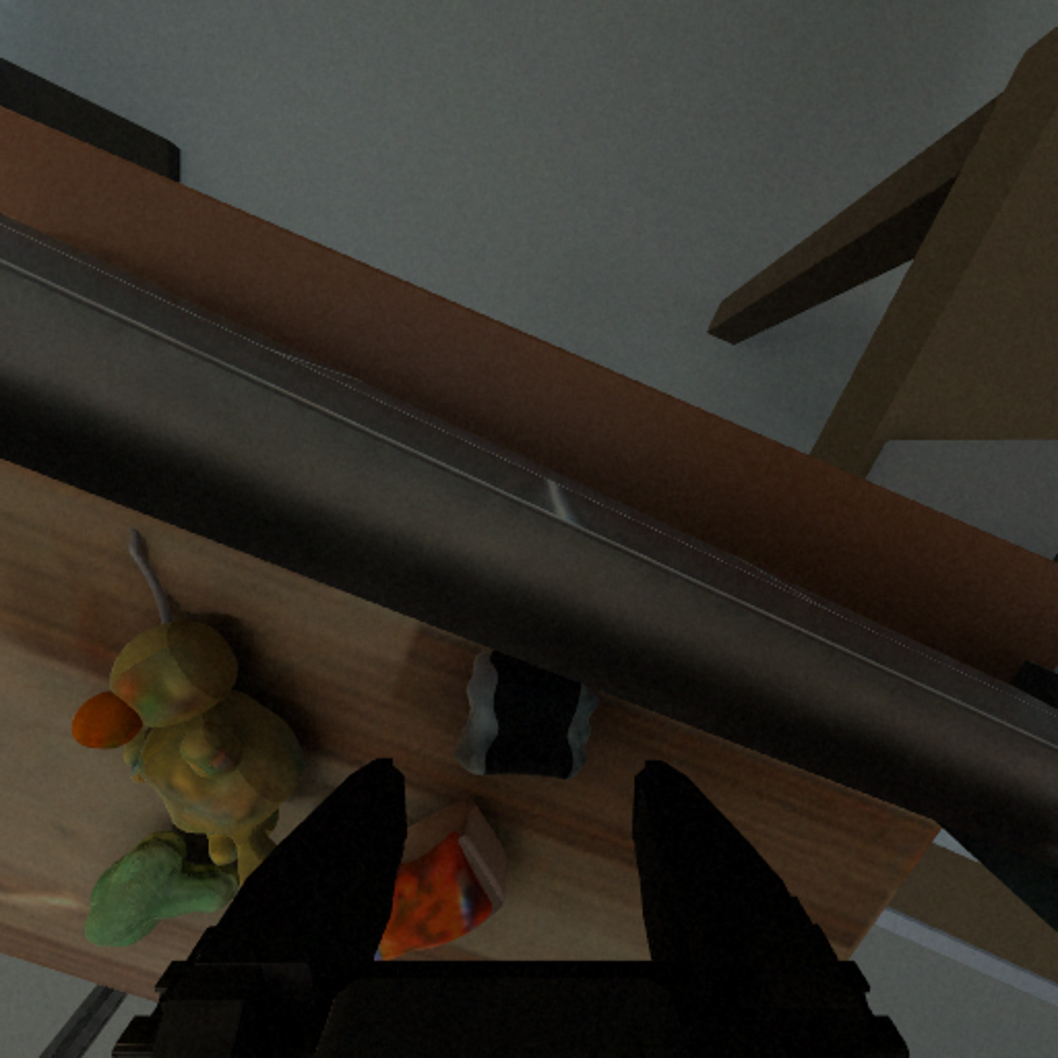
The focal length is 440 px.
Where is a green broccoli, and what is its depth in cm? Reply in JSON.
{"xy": [151, 879], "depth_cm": 14.2}
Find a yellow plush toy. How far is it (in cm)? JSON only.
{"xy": [174, 682], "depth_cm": 12.2}
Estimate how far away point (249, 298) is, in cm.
12.7
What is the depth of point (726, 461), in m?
0.14
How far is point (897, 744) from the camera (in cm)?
4.4
